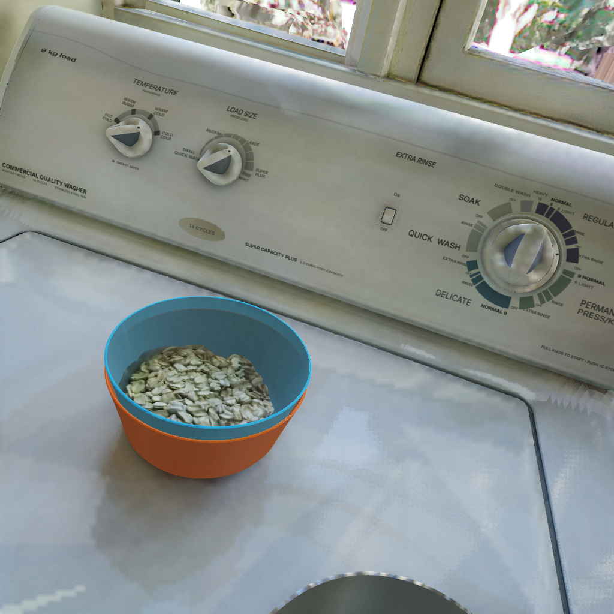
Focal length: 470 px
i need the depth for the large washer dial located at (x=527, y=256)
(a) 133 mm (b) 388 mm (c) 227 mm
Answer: b
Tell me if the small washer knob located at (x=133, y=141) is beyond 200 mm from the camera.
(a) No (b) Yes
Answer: b
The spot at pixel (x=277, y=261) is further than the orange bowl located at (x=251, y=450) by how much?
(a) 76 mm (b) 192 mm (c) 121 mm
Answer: b
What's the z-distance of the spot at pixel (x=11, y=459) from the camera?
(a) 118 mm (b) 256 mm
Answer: b
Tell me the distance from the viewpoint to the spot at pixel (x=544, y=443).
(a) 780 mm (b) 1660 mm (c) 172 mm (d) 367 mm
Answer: d
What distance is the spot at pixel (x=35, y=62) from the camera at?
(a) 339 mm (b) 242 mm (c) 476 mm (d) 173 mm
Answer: c
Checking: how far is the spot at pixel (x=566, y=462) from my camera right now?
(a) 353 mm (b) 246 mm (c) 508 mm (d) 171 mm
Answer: a
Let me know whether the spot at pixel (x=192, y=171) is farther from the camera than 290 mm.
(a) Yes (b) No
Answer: a
